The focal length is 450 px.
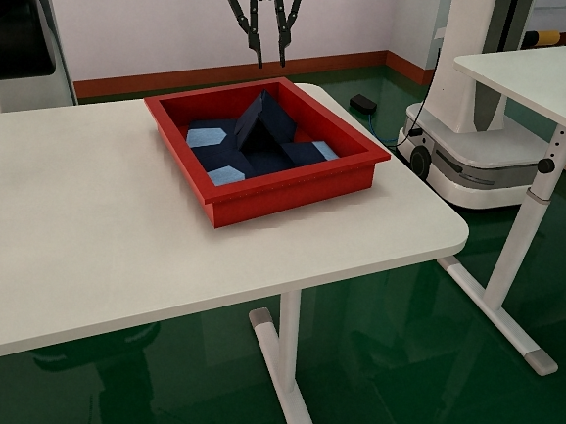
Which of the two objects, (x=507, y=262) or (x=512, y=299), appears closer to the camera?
(x=507, y=262)

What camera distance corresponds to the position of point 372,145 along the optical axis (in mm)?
660

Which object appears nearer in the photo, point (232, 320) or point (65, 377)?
point (65, 377)

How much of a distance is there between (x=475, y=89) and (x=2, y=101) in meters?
1.728

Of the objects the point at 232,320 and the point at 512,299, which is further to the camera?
the point at 512,299

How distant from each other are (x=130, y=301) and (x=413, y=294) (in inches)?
47.56

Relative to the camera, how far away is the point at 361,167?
0.646 metres

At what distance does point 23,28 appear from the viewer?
0.984 meters

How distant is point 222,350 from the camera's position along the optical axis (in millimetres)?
1305

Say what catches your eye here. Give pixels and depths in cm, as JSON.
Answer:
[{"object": "red container", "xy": [337, 132], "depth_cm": 71.4}]

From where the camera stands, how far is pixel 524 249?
126.1 cm

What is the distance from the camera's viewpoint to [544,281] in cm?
157.9

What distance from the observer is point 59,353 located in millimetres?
1276

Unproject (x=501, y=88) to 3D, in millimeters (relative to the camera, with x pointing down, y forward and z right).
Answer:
(-286, 1051, 507)

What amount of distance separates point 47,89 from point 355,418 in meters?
1.264

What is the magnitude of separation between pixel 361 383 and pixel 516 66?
0.932 m

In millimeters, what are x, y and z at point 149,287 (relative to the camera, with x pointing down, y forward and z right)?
(85, 499, -151)

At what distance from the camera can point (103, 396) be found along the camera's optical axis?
3.854 feet
